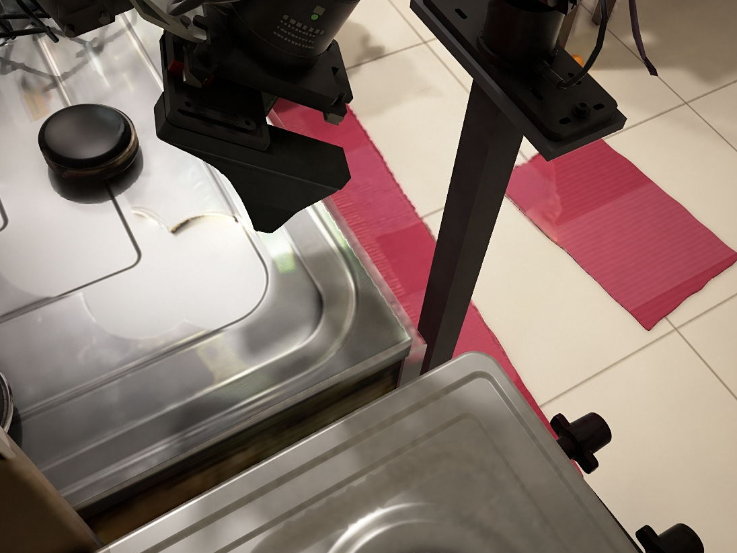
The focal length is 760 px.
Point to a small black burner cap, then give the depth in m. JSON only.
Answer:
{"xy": [91, 131], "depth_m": 0.562}

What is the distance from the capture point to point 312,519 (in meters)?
0.44

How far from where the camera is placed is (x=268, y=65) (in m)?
0.37

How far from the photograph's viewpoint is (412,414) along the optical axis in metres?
0.47

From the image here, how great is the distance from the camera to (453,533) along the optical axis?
0.44m

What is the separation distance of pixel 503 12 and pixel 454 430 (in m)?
0.33

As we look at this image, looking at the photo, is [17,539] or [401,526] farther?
[401,526]

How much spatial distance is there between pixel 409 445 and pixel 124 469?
168mm

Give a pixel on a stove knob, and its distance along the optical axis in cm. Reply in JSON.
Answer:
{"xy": [577, 442], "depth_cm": 49.9}

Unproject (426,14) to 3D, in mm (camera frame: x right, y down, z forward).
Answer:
(52, -234, 676)

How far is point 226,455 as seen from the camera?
1.635ft

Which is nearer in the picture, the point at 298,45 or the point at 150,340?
the point at 298,45

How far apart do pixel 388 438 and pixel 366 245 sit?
1.11 meters

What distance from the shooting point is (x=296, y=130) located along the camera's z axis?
5.659 ft

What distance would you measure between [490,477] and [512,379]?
979 mm

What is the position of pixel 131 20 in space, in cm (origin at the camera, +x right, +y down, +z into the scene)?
(-20.7, -22.4, 67.0)

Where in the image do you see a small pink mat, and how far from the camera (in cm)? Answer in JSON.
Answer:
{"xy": [585, 192], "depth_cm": 167.5}

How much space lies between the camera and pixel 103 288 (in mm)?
522

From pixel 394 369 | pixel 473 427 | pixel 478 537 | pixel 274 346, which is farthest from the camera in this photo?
pixel 394 369

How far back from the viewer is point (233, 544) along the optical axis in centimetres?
42.7
